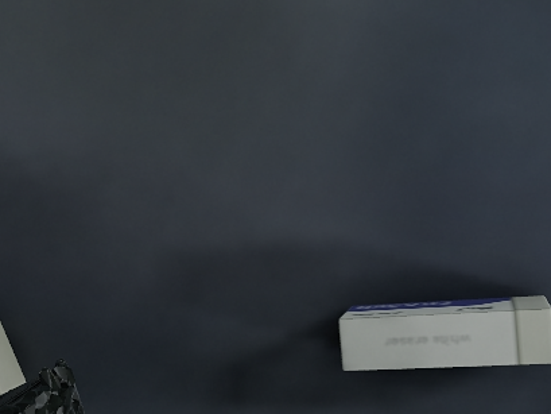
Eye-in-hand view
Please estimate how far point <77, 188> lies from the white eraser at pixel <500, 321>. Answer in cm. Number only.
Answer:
10.3
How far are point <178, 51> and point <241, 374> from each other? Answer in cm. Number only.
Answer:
7.6
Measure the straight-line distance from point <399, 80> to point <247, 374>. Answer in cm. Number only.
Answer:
7.5
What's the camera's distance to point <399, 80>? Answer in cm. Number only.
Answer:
17.0
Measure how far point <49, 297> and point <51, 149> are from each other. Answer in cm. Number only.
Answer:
3.6
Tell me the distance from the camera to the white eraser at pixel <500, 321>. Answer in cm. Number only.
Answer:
14.9
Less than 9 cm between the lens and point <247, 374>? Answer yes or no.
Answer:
no
